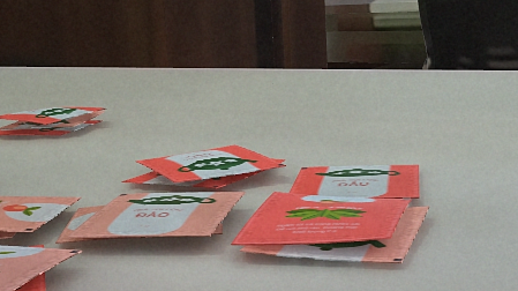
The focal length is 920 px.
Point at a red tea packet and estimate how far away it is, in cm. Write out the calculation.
Position in the image: (295, 211)
Edge pixels: (249, 219), (401, 216)
Span in pixels = √((401 - 249)² + (219 - 216)²) = 152 px
Real span ≈ 6.5 cm
Depth = focal length × real span / span in pixels = 920 × 6.5 / 152 = 39.3 cm
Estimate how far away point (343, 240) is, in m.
0.360
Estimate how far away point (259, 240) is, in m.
0.375
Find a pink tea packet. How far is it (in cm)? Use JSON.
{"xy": [121, 217], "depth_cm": 41.7}
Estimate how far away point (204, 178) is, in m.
0.490
